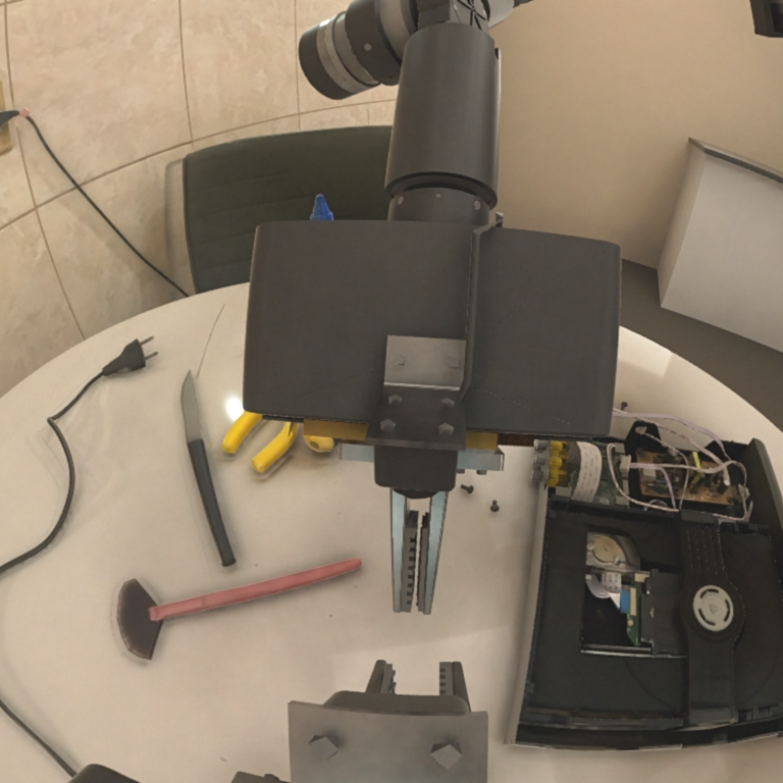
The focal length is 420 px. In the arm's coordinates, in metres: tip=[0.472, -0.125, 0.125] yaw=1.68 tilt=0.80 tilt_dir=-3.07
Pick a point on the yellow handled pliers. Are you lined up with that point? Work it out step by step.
Yellow handled pliers: at (277, 452)
Going straight down, the gripper lands at: (419, 707)
Error right in the image ≈ -0.109 m
Error up in the image ≈ 0.165 m
Image right, in the arm's axes = (cos(yaw), sin(yaw)) = (cos(1.68), sin(1.68)) = (-0.109, 0.994)
Image up, in the arm's axes = (-sin(yaw), cos(yaw)) = (-0.994, -0.109)
Move = error right * image right + error up * image up = -0.109 * (-0.109, 0.994) + 0.165 * (-0.994, -0.109) = (-0.152, -0.126) m
New position = tip + move = (0.472, -0.125) + (-0.152, -0.126) = (0.320, -0.251) m
Distance to move = sqrt((-0.152)^2 + (-0.126)^2) = 0.197 m
Lined up (within 0.02 m)? 0.197 >= 0.02, so no
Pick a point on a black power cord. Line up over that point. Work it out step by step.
Black power cord: at (119, 364)
Going straight down, the gripper lands at: (419, 707)
Error right in the image ≈ -0.327 m
Error up in the image ≈ 0.260 m
Image right, in the arm's axes = (cos(yaw), sin(yaw)) = (cos(1.68), sin(1.68)) = (-0.109, 0.994)
Image up, in the arm's axes = (-sin(yaw), cos(yaw)) = (-0.994, -0.109)
Move = error right * image right + error up * image up = -0.327 * (-0.109, 0.994) + 0.260 * (-0.994, -0.109) = (-0.223, -0.353) m
New position = tip + move = (0.472, -0.125) + (-0.223, -0.353) = (0.249, -0.478) m
Distance to move = sqrt((-0.223)^2 + (-0.353)^2) = 0.418 m
Lined up to begin with (within 0.02 m)? 0.418 >= 0.02, so no
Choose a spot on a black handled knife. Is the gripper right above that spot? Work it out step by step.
Black handled knife: at (194, 437)
Going straight down, the gripper lands at: (419, 707)
Error right in the image ≈ -0.189 m
Error up in the image ≈ 0.177 m
Image right, in the arm's axes = (cos(yaw), sin(yaw)) = (cos(1.68), sin(1.68)) = (-0.109, 0.994)
Image up, in the arm's axes = (-sin(yaw), cos(yaw)) = (-0.994, -0.109)
Move = error right * image right + error up * image up = -0.189 * (-0.109, 0.994) + 0.177 * (-0.994, -0.109) = (-0.155, -0.207) m
New position = tip + move = (0.472, -0.125) + (-0.155, -0.207) = (0.317, -0.332) m
Distance to move = sqrt((-0.155)^2 + (-0.207)^2) = 0.259 m
Lined up (within 0.02 m)? 0.259 >= 0.02, so no
